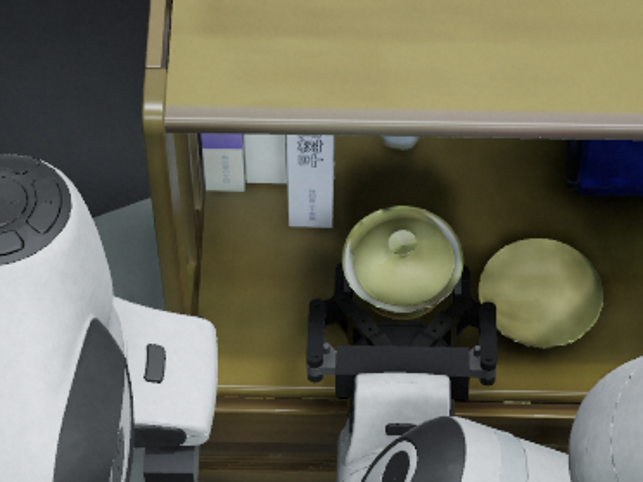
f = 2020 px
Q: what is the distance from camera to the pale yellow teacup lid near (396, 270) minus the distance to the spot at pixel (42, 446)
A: 2.0 ft
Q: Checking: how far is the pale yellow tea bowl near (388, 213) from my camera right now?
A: 4.9 ft
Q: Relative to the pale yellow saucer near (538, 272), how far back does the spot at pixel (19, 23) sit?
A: 2.5 ft
